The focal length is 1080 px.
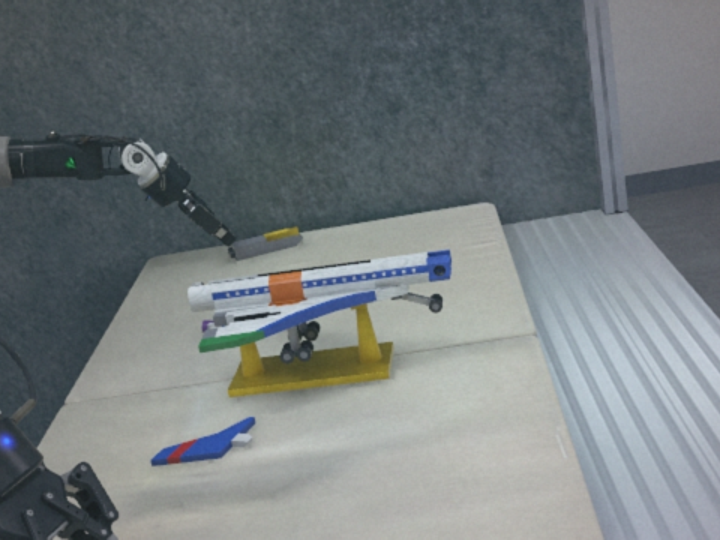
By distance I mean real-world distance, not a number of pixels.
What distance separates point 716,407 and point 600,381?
0.486 ft

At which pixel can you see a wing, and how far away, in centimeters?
[239,327], 125.3 centimeters

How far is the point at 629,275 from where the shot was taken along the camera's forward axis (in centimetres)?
160.6

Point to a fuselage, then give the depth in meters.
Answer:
[339,281], 1.287 meters

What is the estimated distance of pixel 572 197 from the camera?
6.367 feet

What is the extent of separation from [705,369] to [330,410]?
1.470 ft

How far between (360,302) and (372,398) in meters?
0.114

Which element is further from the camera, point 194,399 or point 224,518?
point 194,399

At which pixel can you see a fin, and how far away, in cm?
(224, 443), 119.8 cm

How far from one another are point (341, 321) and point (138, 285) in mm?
472

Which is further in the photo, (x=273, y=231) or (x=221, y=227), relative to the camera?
(x=273, y=231)

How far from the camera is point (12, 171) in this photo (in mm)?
1723

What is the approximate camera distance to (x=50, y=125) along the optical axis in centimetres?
191.0

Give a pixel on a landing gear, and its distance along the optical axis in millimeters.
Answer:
[291,347], 1305 millimeters

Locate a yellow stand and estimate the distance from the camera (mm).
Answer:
(272,372), 1348 mm

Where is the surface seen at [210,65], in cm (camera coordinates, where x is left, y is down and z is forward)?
(25.9, -35.5, 187.2)

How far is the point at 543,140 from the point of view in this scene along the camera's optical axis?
6.257 feet

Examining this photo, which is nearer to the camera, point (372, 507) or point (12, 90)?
point (372, 507)

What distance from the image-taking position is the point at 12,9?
1.845 m

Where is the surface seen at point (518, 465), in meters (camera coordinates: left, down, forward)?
(-0.156, 0.193, 1.061)

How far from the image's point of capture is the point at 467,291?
153.1 cm

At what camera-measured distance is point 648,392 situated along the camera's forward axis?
125.5 centimetres
